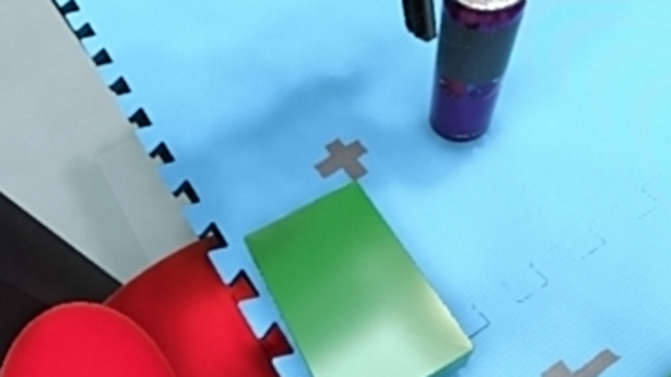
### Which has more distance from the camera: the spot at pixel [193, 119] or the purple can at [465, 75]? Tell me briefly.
I think the spot at pixel [193, 119].

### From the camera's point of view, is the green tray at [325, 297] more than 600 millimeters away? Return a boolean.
false

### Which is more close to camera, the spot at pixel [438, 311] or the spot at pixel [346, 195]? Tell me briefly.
Should be the spot at pixel [438, 311].

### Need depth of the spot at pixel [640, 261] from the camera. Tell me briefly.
379 millimeters, roughly.

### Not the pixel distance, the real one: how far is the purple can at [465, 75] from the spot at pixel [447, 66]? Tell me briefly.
Roughly 15 millimeters.

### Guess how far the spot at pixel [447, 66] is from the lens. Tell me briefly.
Estimated at 386 millimeters.

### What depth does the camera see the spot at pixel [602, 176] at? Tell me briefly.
About 423 millimeters.

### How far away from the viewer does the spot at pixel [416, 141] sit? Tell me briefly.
The spot at pixel [416, 141] sits about 462 millimeters away.

